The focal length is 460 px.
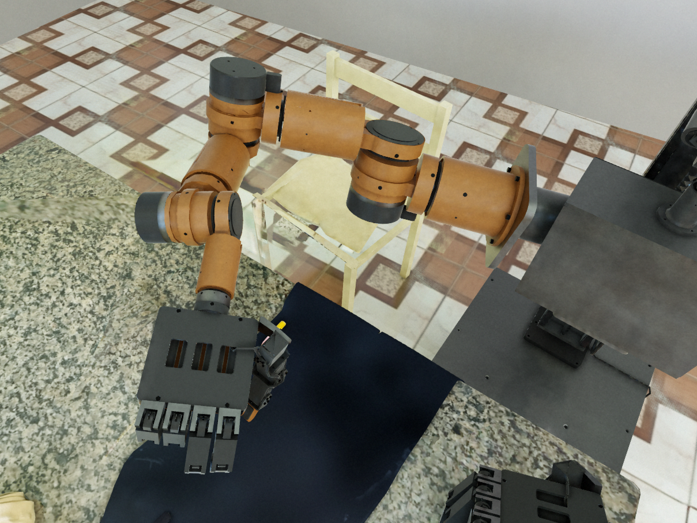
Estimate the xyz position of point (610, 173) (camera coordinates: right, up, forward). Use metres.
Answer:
(0.477, 0.161, 0.849)

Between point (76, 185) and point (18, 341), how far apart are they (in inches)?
16.36

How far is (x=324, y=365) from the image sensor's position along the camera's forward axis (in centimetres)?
81.4

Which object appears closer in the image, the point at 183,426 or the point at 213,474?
the point at 183,426

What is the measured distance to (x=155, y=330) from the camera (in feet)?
1.84

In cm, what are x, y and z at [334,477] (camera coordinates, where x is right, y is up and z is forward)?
(-2.2, -33.1, 70.7)

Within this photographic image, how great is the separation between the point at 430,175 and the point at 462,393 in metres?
0.41

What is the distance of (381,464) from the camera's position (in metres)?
0.72

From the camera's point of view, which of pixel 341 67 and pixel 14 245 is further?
pixel 341 67

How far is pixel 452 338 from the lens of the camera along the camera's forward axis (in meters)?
1.38

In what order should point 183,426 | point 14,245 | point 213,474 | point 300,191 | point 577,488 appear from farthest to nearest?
point 300,191
point 14,245
point 213,474
point 577,488
point 183,426

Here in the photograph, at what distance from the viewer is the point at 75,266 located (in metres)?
0.94

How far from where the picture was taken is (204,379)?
21.66 inches

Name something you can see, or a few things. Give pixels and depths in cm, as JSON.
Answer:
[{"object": "wooden chair", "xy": [312, 192], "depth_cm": 171.1}]

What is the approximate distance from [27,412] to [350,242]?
1.04 m

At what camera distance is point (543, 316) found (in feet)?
4.41

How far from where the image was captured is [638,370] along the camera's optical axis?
1350mm

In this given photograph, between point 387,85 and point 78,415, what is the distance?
1210mm
